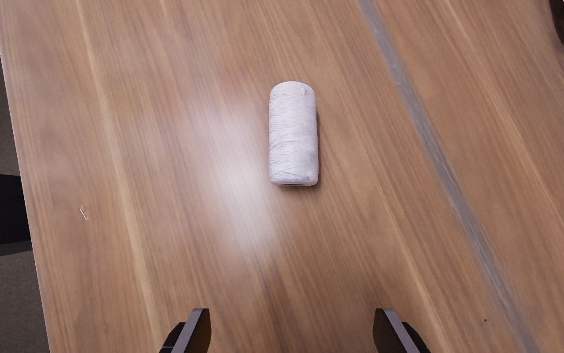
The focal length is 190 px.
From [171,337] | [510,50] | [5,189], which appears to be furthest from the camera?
[5,189]

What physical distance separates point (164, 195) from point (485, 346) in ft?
1.233

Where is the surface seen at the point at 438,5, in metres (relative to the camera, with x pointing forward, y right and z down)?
(0.244, 0.199, -0.218)

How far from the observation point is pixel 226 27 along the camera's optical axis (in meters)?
0.244

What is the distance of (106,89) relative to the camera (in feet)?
0.775

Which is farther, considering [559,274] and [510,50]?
[510,50]

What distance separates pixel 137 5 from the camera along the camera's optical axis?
0.250 metres

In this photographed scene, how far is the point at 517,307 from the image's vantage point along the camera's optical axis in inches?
7.84

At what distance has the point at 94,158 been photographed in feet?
0.740

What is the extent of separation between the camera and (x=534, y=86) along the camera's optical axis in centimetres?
22.9

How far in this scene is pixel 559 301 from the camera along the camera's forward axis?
0.199 m

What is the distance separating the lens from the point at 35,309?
102.6 centimetres

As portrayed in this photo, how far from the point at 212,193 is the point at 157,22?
0.769 ft

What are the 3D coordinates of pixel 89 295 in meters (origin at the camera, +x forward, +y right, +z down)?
(0.207, -0.209, 0.129)

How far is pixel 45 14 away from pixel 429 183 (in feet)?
1.729

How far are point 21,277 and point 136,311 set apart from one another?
157.9cm

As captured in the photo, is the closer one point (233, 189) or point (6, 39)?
point (233, 189)
